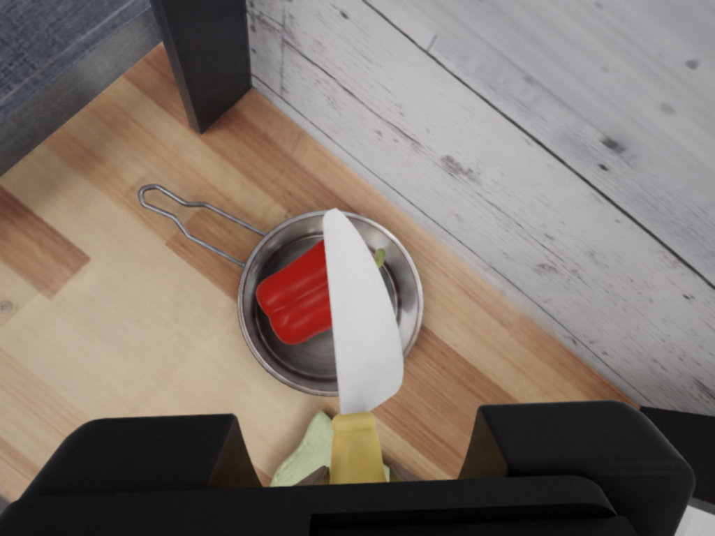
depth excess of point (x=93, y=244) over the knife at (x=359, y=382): 0.080 m
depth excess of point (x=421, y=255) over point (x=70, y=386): 0.050 m
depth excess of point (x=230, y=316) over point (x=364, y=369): 0.085 m
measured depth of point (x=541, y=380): 0.269 m
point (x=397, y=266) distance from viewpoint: 0.251 m
